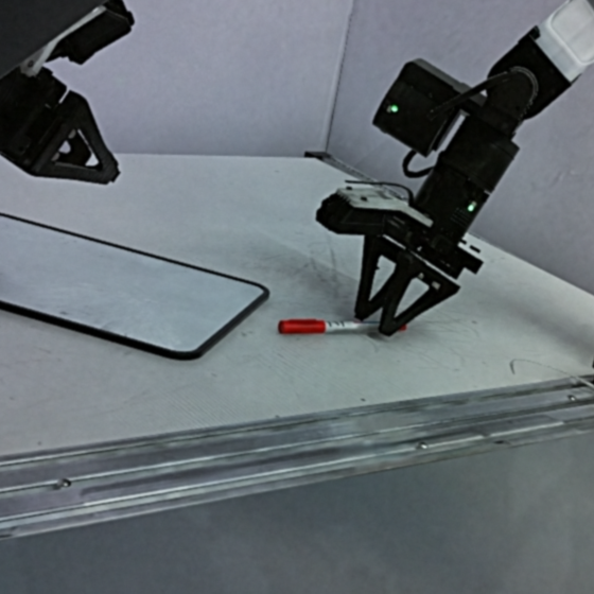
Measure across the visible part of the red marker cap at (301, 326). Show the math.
True span ~ 4.3 cm
Opposite edges: (277, 326), (325, 326)
Apparent span = 325 - 277 = 48 px
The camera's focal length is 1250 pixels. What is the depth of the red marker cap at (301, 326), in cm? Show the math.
Depth = focal length * true span / apparent span = 1250 * 4.3 / 48 = 112.0 cm
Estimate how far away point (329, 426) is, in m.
0.889
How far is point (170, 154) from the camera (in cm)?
165.3
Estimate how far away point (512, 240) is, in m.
1.550
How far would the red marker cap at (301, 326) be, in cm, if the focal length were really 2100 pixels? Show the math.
Depth = focal length * true span / apparent span = 2100 * 4.3 / 48 = 188.1 cm
